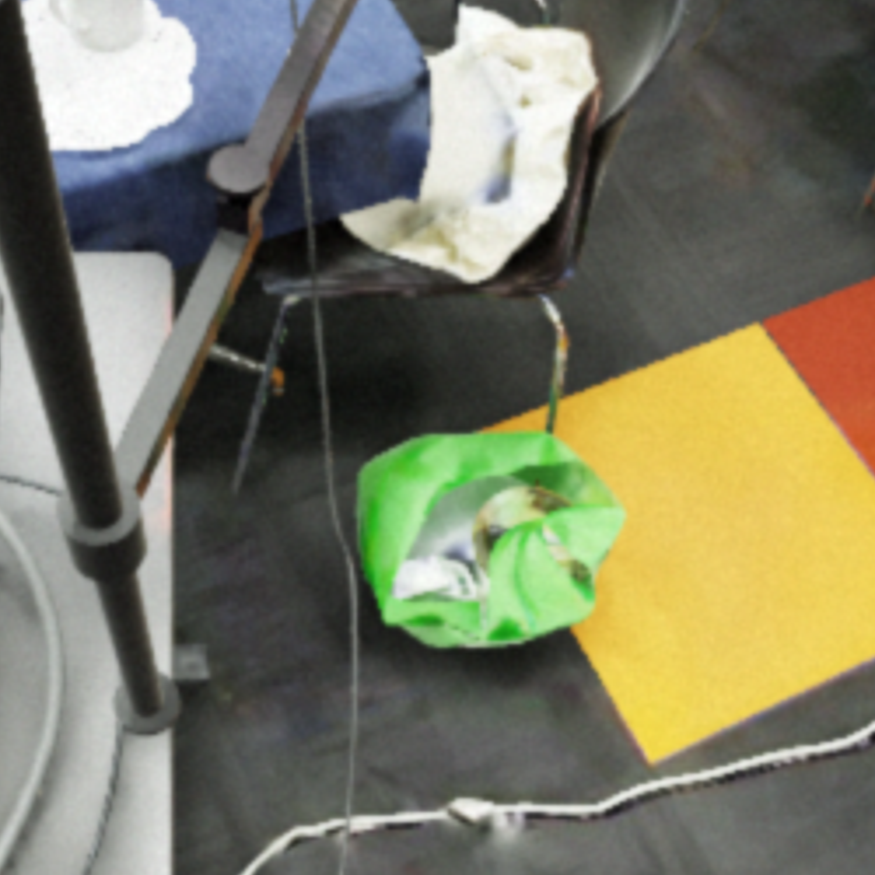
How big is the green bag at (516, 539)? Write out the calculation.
True size ≈ 35.4 cm
Opposite edges: (357, 539), (615, 539)
Apparent size = 615 - 357 = 258 px
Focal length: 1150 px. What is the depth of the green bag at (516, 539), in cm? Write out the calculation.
Depth = focal length · true size / apparent size = 1150 · 35.4 / 258 = 157.8 cm
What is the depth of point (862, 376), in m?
2.023
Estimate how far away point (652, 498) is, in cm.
190.3
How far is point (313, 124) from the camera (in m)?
1.241
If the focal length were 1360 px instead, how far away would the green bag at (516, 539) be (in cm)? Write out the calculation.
Depth = focal length · true size / apparent size = 1360 · 35.4 / 258 = 186.6 cm
